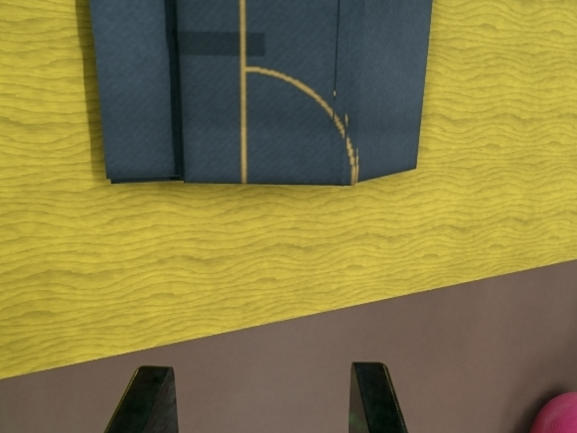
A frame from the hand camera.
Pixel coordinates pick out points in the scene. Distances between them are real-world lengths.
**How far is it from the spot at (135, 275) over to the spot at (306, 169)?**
~11.5 centimetres

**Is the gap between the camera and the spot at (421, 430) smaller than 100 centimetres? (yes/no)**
yes

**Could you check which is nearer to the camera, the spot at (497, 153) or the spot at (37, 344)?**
the spot at (37, 344)

